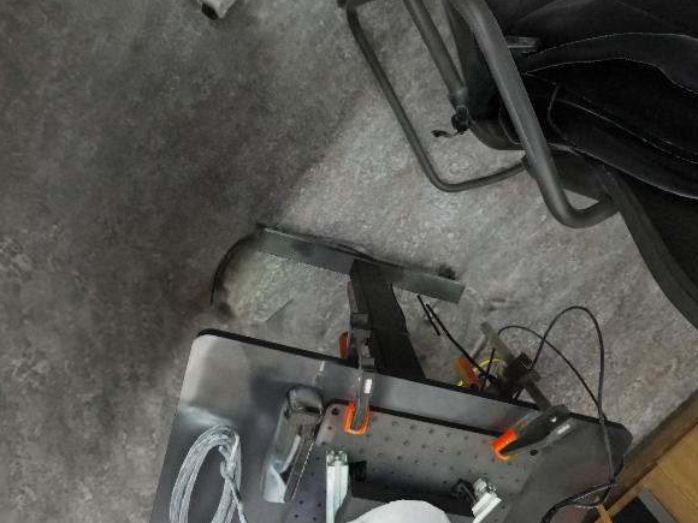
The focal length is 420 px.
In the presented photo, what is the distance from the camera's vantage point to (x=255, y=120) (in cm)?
109.5

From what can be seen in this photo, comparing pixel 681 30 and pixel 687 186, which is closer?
pixel 687 186

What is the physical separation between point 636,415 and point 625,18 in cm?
157.7

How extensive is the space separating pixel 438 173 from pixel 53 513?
5.756 ft

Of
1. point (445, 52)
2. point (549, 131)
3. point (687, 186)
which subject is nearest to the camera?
point (687, 186)

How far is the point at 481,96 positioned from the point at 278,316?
3.012 feet

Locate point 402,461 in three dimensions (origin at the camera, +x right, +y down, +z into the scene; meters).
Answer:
(0.069, 0.257, 0.561)

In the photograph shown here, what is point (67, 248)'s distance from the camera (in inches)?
46.43

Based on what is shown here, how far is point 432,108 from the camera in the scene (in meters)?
1.122

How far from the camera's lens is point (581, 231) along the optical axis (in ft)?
4.262

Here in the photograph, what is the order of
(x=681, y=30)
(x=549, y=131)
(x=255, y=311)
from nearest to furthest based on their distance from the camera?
(x=681, y=30) < (x=549, y=131) < (x=255, y=311)

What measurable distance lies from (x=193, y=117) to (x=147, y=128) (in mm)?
122

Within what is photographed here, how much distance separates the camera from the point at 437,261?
4.245ft

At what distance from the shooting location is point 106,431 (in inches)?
55.83

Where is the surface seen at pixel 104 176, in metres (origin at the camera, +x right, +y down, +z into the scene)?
(-0.655, -0.236, 1.115)

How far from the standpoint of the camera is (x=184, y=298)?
1267mm

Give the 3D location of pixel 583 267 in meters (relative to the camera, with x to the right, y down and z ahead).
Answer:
(0.754, 0.010, 1.347)

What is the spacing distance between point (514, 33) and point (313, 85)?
588mm

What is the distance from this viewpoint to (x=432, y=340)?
140.0 centimetres

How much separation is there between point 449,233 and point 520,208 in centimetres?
22.7

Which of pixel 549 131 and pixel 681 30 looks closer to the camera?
pixel 681 30

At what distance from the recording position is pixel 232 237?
1209 mm

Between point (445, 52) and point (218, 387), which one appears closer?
point (218, 387)
